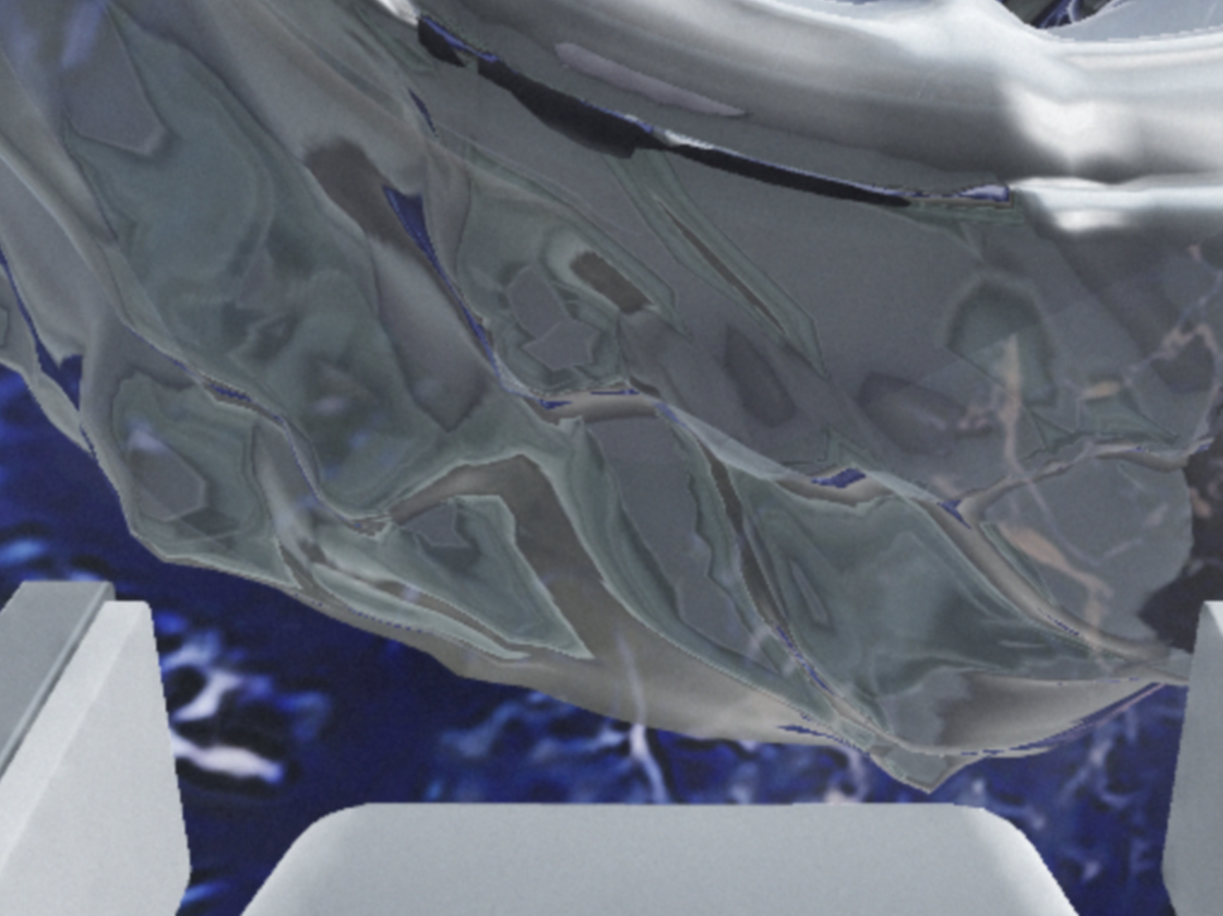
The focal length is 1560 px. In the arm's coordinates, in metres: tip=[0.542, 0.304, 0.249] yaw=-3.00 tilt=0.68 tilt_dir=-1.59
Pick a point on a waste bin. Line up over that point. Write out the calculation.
Waste bin: pixel (589, 131)
Spot straight below the gripper: (548, 712)
Error right in the picture ≈ -0.009 m (as if seen from straight overhead; perspective puts the point's pixel right of the landing spot)
Error up in the picture ≈ 0.046 m
Picture right, in the arm's axes = (cos(yaw), sin(yaw)) = (cos(-3.00), sin(-3.00)) = (-0.990, -0.141)
Picture up, in the arm's axes = (-sin(yaw), cos(yaw)) = (0.141, -0.990)
Move = error right × picture right + error up × picture up = -0.009 × (-0.990, -0.141) + 0.046 × (0.141, -0.990) = (0.015, -0.044) m
Target = tip + move = (0.542, 0.304) + (0.015, -0.044) = (0.557, 0.260) m
Distance to move = √(0.015² + (-0.044)²) = 0.046 m
Already lined up (within 0.02 m)? 0.046 ≥ 0.02, so no
